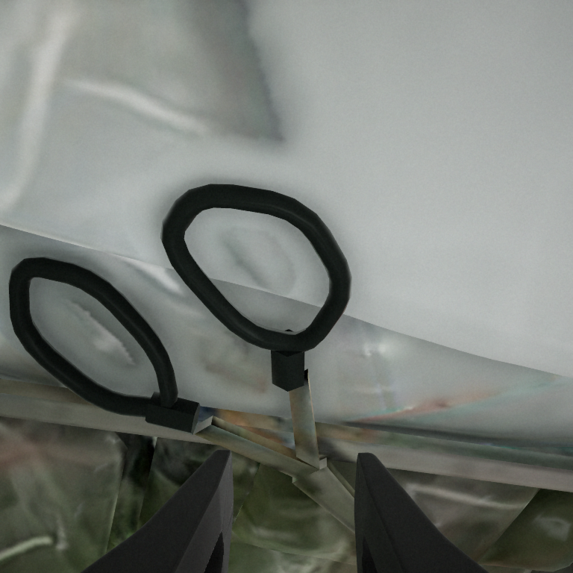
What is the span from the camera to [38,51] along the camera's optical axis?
9.8cm

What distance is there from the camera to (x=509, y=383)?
157 mm

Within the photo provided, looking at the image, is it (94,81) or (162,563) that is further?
(94,81)

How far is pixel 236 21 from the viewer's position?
99mm

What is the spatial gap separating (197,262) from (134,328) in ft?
0.082

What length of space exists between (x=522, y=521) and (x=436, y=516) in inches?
1.70

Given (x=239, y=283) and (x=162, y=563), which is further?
(x=239, y=283)

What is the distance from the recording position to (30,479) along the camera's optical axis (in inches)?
7.13

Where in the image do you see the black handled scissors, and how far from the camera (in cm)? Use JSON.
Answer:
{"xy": [304, 470], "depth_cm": 16.0}

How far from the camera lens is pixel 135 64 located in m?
0.101

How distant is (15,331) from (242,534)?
0.334 feet

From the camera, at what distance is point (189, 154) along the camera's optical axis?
109mm

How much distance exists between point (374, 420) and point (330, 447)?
0.048ft

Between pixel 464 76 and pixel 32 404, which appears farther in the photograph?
pixel 32 404

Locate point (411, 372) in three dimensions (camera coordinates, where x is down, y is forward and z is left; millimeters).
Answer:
(23, 155, -33)

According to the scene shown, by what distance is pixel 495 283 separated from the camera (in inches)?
5.09

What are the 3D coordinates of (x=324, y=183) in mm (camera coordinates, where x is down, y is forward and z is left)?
(-20, 115, -7)

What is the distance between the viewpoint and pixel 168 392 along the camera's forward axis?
0.146 metres
